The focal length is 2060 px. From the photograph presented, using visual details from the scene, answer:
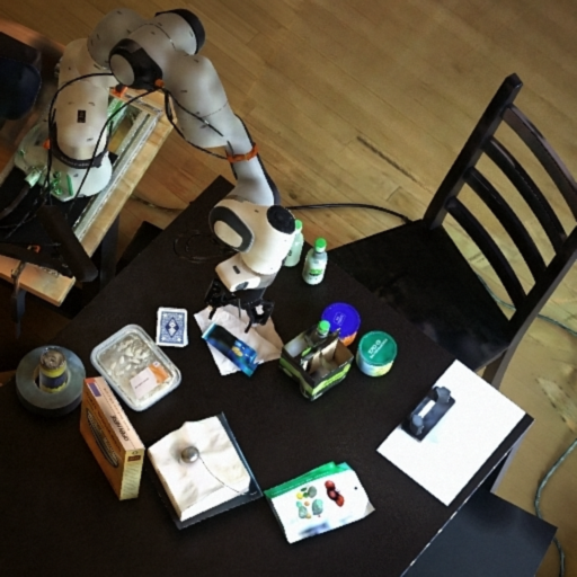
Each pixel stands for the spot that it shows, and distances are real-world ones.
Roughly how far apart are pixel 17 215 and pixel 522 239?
1204 millimetres

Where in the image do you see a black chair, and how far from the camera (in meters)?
(429, 286), 5.145 meters

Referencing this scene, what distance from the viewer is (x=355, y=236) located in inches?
224.71

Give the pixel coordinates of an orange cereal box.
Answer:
(96, 426)

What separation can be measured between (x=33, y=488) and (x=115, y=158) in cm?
81.0

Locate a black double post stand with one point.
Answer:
[415, 424]

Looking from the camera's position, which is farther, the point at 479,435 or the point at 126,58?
the point at 479,435

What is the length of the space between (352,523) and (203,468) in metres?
0.355

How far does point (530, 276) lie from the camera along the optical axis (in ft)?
18.738

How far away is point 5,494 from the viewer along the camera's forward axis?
4476 mm

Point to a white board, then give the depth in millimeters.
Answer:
(433,470), 4600 millimeters

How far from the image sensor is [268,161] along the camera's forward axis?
5.784 metres

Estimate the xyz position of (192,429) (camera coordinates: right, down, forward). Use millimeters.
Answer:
(-210, 308, 4489)

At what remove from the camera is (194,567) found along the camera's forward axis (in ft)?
14.583

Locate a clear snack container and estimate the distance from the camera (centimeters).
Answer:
(125,348), 459.1 centimeters

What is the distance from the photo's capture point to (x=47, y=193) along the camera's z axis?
184.19 inches

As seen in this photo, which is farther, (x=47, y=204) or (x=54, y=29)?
(x=54, y=29)

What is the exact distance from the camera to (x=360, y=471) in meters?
4.586

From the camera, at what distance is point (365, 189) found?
227.47 inches

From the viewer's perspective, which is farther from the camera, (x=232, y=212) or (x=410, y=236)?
(x=410, y=236)

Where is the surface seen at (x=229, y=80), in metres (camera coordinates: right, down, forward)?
(-0.169, -0.594, 5.890)

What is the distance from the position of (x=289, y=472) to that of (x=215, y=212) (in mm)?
655
